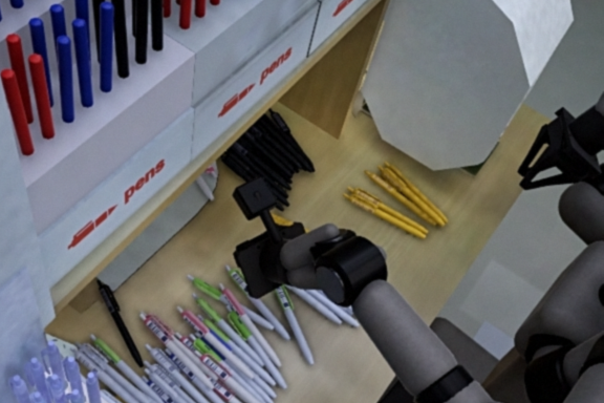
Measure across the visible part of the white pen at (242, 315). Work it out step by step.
Actual size ≈ 14.5 cm
Endpoints: (219, 283), (279, 366)
Apparent size = √((279 − 219)² + (366 − 283)²) = 102 px
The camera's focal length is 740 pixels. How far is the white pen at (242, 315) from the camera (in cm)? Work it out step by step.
Depth = focal length × actual size ÷ apparent size = 740 × 14.5 ÷ 102 = 105.2 cm
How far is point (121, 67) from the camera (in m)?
0.609
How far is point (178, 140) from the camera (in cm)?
71.6
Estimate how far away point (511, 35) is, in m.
0.941
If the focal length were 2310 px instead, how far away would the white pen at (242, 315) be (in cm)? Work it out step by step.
Depth = focal length × actual size ÷ apparent size = 2310 × 14.5 ÷ 102 = 328.4 cm
